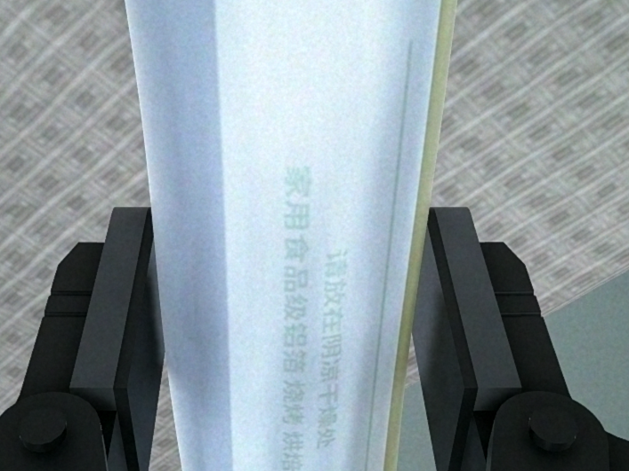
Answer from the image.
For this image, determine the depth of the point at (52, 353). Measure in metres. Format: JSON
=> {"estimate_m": 0.112}
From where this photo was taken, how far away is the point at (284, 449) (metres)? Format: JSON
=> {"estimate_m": 0.123}
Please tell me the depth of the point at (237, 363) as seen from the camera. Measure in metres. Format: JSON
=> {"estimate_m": 0.114}
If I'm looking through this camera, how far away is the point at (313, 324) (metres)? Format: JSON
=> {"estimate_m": 0.108}
